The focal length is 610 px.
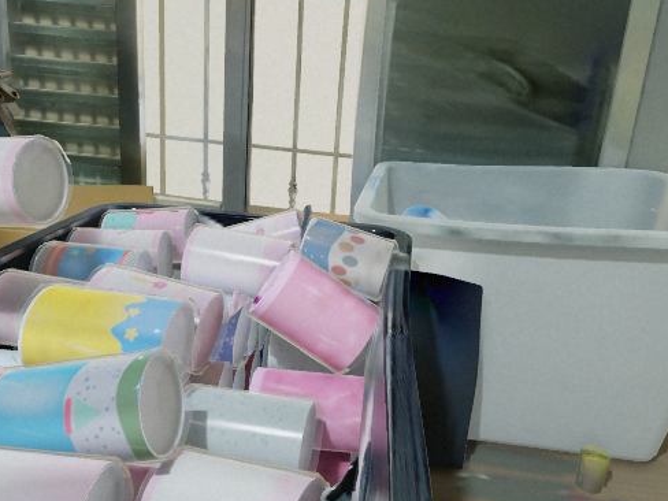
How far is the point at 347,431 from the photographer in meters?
0.529

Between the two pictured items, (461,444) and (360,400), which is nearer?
(360,400)

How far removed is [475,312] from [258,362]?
0.325 m

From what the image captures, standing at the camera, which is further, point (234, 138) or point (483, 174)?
point (234, 138)

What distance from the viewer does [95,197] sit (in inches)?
53.01

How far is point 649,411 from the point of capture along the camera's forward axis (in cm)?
90.9

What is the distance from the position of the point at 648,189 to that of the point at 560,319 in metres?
0.444

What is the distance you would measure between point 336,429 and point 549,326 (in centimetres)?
47.3

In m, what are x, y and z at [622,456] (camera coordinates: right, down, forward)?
(0.464, 0.331, 0.952)

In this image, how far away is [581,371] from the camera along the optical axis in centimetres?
90.1

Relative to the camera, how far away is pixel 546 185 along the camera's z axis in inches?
46.32

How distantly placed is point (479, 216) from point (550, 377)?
403 millimetres

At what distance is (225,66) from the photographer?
1233 millimetres

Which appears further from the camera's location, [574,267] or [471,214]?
[471,214]

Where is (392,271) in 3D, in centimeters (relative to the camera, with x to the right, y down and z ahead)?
(6.5, 2.3, 66.4)

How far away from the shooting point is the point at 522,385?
92.7 centimetres

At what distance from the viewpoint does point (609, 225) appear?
1.173m

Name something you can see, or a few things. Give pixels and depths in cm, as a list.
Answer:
- pink cylindrical container (304, 292): 54.1 cm
- large plastic tub (605, 263): 82.5 cm
- pastel cup (39, 171): 49.3 cm
